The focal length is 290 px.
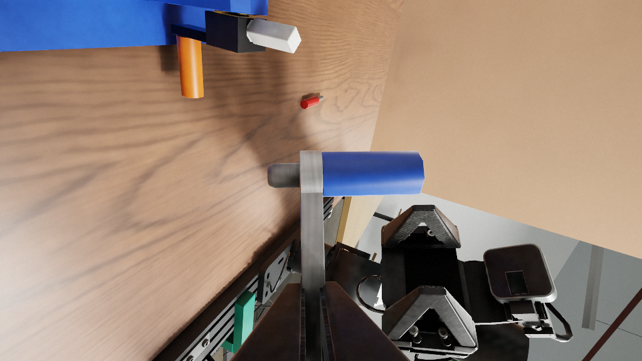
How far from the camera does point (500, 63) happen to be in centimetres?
76.0

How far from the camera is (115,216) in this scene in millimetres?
206

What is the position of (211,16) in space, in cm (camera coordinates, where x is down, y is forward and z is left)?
(-8.8, 15.9, 5.9)

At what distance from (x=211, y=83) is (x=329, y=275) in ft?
1.09

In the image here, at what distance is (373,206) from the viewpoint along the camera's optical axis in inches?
62.43

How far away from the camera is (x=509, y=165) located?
0.83 metres

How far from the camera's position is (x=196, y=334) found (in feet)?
1.04

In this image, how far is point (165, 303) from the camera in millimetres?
281

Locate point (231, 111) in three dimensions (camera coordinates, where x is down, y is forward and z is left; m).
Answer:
(-0.067, 0.286, 0.087)

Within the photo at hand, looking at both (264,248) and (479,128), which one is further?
(479,128)

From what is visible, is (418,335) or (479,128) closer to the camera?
(418,335)

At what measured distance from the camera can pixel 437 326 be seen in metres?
0.23

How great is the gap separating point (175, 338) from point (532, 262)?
0.34 metres

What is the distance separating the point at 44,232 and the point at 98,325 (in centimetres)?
9.4

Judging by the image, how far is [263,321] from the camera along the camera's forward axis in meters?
0.07

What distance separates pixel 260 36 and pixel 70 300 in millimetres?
209
